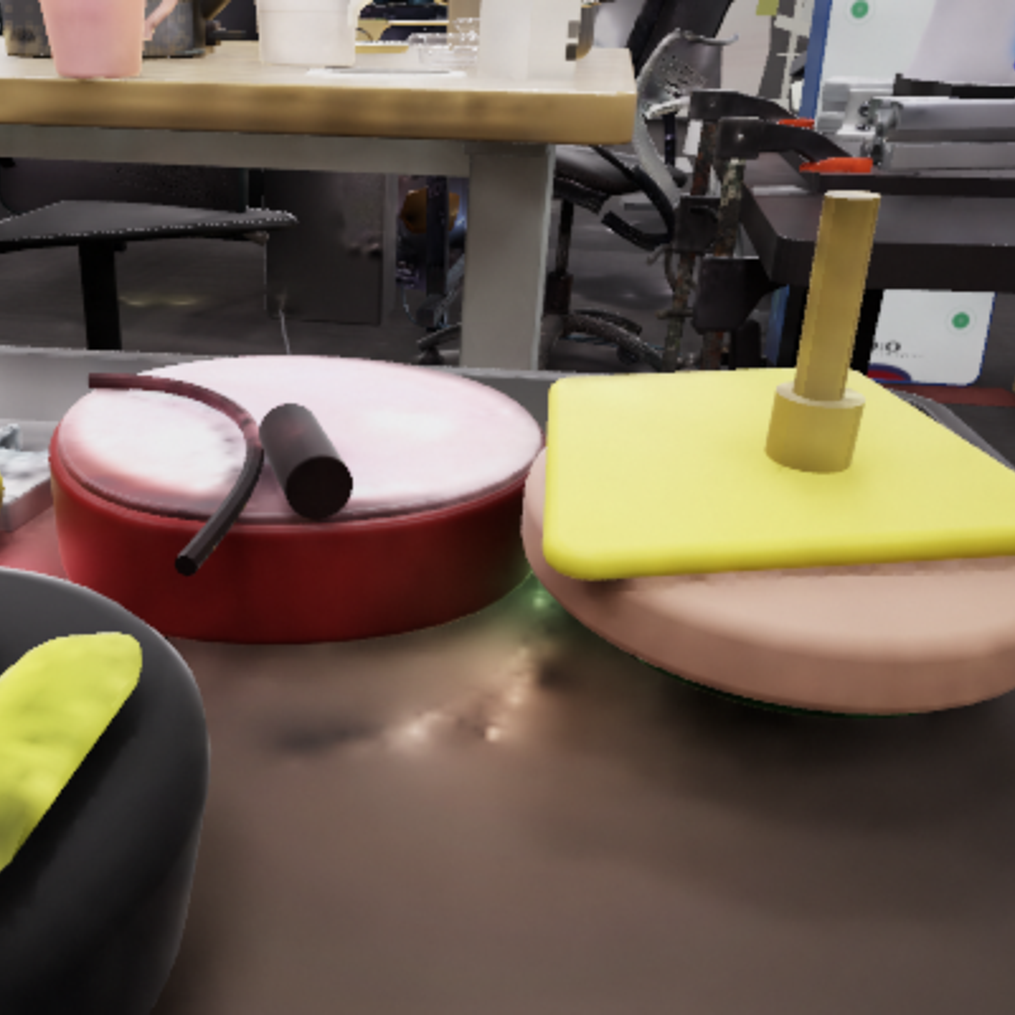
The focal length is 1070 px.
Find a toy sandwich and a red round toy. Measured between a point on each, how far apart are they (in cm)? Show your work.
Toy sandwich: pixel (828, 407), depth ≈ 17.1 cm
Red round toy: pixel (206, 539), depth ≈ 18.1 cm
Difference across the image ≈ 10.4 cm
Depth difference = 18.1 - 17.1 = 1.0 cm
Distance = sqrt(difference across the image^2 + depth difference^2) = sqrt(10.4^2 + 1.0^2) = 10.4 cm
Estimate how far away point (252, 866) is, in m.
0.155
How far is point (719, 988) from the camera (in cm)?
13.7
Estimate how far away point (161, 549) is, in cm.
20.2
